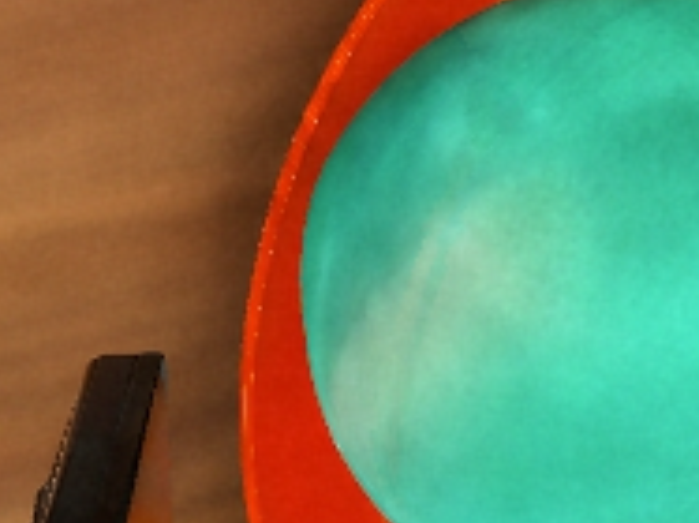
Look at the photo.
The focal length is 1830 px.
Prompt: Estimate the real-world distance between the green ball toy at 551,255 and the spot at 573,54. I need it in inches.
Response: Roughly 0.8 inches.

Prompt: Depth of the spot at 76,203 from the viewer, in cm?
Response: Roughly 22.0 centimetres.

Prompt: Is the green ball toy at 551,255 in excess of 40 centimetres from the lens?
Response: No.

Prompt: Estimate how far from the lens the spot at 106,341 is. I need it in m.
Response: Roughly 0.227 metres.

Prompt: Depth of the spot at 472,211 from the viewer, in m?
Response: Roughly 0.162 metres.

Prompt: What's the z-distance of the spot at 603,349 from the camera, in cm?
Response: Roughly 15.8 centimetres.

